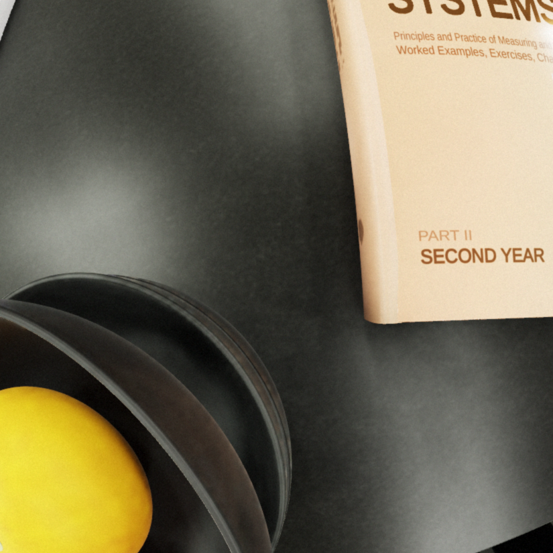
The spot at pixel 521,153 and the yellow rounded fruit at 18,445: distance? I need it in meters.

I'd say 0.223 meters.

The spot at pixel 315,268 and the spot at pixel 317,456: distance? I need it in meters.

I'd say 0.103 meters.

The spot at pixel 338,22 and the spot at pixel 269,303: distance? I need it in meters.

I'd say 0.151 meters.

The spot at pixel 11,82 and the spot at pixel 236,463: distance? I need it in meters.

I'd say 0.301 meters.

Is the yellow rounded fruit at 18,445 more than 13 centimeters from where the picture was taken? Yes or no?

No

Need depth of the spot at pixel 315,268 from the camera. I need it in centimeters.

About 23.0 centimeters from the camera.

